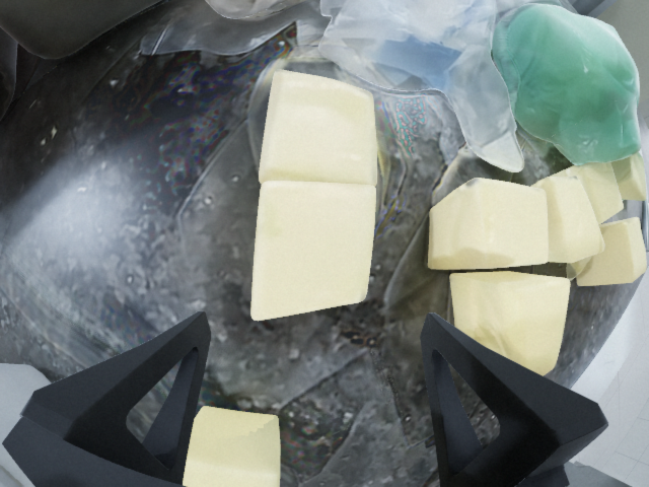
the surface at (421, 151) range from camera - 26.3 cm
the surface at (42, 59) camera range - 21.5 cm
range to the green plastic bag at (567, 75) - 17.1 cm
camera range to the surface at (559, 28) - 16.9 cm
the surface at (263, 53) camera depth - 25.2 cm
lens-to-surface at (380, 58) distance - 24.9 cm
